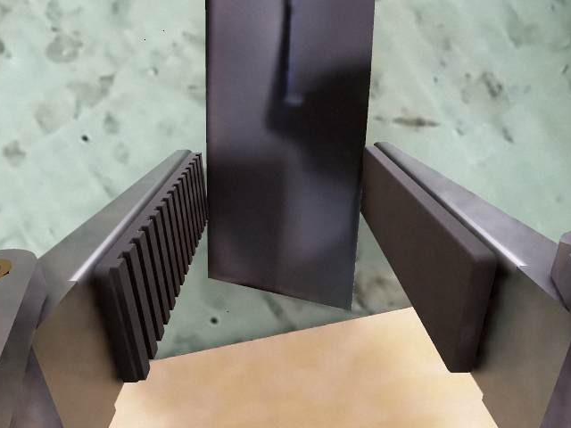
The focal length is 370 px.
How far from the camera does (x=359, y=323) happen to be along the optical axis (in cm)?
16.7

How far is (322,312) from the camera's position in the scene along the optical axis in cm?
17.0

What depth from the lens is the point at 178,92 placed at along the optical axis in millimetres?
172

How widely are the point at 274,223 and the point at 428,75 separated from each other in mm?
111

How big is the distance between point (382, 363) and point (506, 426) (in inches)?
5.02

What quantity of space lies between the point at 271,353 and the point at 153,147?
111mm

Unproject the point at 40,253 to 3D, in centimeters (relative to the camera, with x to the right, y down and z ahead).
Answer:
(-11.9, 1.9, 17.5)

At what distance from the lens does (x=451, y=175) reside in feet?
0.551

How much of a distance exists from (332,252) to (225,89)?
2.23 inches

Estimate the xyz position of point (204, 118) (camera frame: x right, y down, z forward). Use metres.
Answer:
(-0.038, -0.045, 0.172)

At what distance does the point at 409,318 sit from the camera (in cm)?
16.7

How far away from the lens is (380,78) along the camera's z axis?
6.65 inches

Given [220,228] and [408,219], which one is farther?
[220,228]

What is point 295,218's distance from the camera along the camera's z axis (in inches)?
4.26

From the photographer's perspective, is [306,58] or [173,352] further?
[173,352]

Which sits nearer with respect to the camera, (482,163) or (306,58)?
(306,58)

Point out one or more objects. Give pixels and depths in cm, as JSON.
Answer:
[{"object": "dark strip", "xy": [260, 238], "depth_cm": 11.0}]

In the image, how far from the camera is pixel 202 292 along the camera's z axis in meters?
0.172
